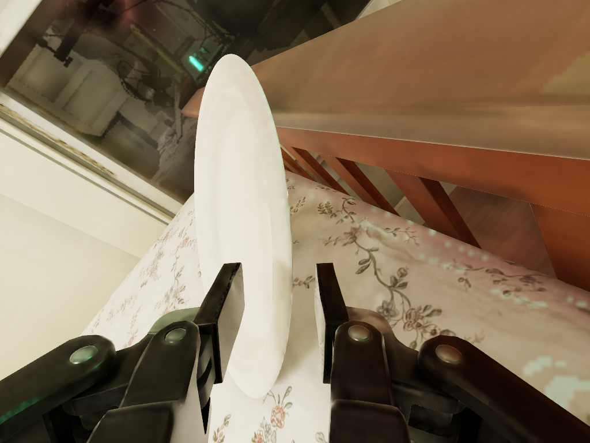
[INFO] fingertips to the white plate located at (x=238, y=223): 5.6 inches
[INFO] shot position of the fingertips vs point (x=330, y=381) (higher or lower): higher
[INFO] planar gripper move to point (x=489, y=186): 4.2 inches right, 1.2 inches up
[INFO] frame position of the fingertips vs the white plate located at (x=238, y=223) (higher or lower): lower
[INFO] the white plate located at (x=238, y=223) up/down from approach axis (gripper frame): 0.8 inches down
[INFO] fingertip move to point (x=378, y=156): 2.6 inches right, 1.6 inches up, 4.3 inches forward
